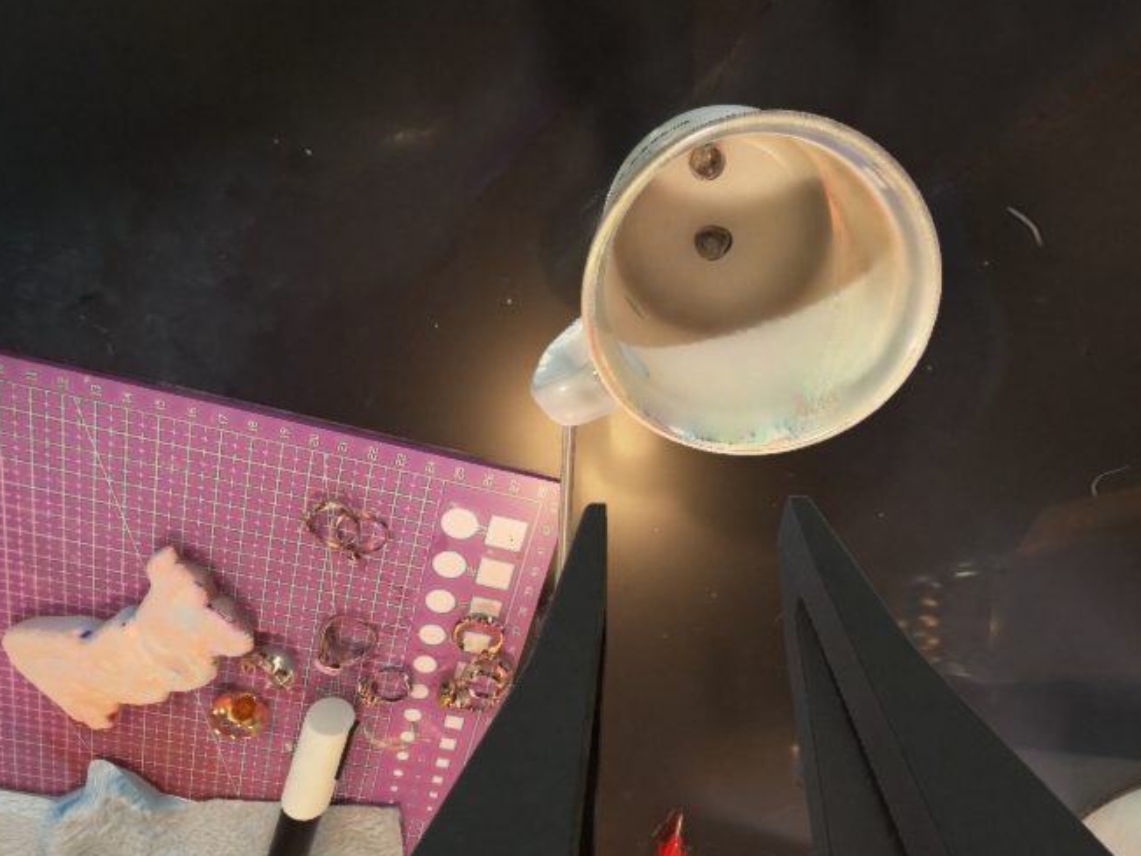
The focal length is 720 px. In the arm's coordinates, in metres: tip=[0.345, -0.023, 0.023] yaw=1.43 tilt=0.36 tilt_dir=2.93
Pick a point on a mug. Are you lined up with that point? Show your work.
Mug: pixel (790, 284)
Where the gripper would land: (650, 299)
Error right in the image ≈ 0.044 m
Error up in the image ≈ 0.004 m
Image right, in the arm's axes = (cos(yaw), sin(yaw)) = (cos(1.43), sin(1.43)) = (0.140, 0.990)
Image up, in the arm's axes = (-sin(yaw), cos(yaw)) = (-0.990, 0.140)
Move = error right * image right + error up * image up = 0.044 * (0.140, 0.990) + 0.004 * (-0.990, 0.140) = (0.002, 0.044) m
Target = tip + move = (0.345, -0.023) + (0.002, 0.044) = (0.347, 0.021) m
Distance to move = sqrt(0.002^2 + 0.044^2) = 0.044 m
Lined up (within 0.02 m)? 0.044 >= 0.02, so no
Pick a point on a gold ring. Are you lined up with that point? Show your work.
Gold ring: pixel (242, 715)
Where the gripper would land: (650, 299)
Error right in the image ≈ -0.158 m
Error up in the image ≈ -0.167 m
Image right, in the arm's axes = (cos(yaw), sin(yaw)) = (cos(1.43), sin(1.43)) = (0.140, 0.990)
Image up, in the arm's axes = (-sin(yaw), cos(yaw)) = (-0.990, 0.140)
Move = error right * image right + error up * image up = -0.158 * (0.140, 0.990) + (-0.167) * (-0.990, 0.140) = (0.143, -0.180) m
Target = tip + move = (0.345, -0.023) + (0.143, -0.180) = (0.488, -0.203) m
Distance to move = sqrt(0.143^2 + (-0.180)^2) = 0.230 m
Lined up (within 0.02 m)? 0.230 >= 0.02, so no
